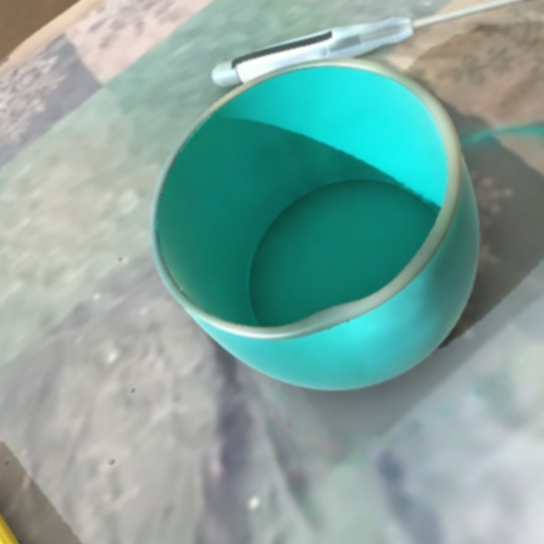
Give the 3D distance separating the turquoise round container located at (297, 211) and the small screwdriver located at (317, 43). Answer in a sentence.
A straight line from the turquoise round container located at (297, 211) to the small screwdriver located at (317, 43) would be 0.066 m long.
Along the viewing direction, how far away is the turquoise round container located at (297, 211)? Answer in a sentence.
In this image, the depth of the turquoise round container located at (297, 211) is roughly 0.177 m.
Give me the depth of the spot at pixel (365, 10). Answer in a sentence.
The camera is separated from the spot at pixel (365, 10) by 0.208 m.
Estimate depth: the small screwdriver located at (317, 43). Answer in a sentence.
Looking through the camera, the small screwdriver located at (317, 43) is about 0.192 m away.
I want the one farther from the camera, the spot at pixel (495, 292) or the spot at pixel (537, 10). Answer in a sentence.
Ranking the spot at pixel (495, 292) and the spot at pixel (537, 10) by depth, the farther comes out as the spot at pixel (537, 10).
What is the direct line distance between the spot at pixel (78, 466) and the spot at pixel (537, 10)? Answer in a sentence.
As the crow flies, the spot at pixel (78, 466) to the spot at pixel (537, 10) is 0.208 m.
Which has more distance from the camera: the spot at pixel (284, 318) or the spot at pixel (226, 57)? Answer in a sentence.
As for the spot at pixel (226, 57) and the spot at pixel (284, 318), the farther away is the spot at pixel (226, 57).
